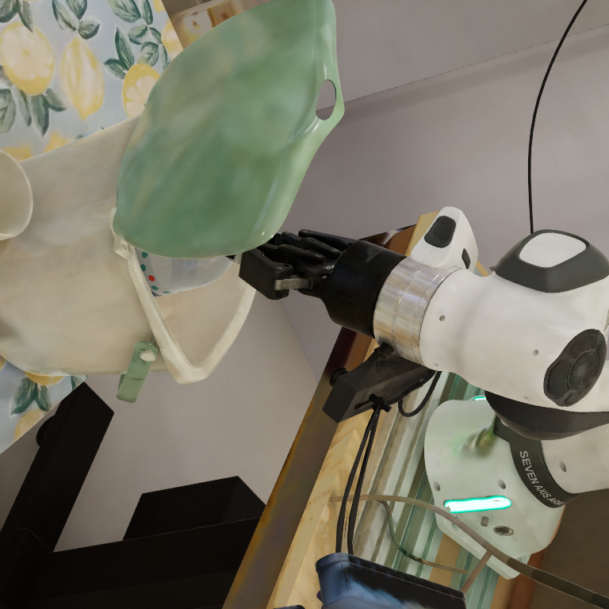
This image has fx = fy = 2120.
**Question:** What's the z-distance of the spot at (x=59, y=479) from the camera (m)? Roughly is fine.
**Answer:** ~3.0 metres.

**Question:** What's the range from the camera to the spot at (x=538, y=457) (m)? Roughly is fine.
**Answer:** ~2.3 metres.

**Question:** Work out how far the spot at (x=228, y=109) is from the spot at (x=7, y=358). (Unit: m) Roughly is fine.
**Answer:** ~0.4 metres.

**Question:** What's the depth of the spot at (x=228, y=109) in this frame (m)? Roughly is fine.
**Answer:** ~1.8 metres.

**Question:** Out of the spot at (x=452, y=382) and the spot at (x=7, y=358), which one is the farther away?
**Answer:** The spot at (x=452, y=382).

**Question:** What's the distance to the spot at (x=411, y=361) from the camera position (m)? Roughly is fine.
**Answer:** ~1.8 metres.

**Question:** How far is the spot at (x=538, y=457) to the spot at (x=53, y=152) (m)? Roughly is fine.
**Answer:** ~0.6 metres.

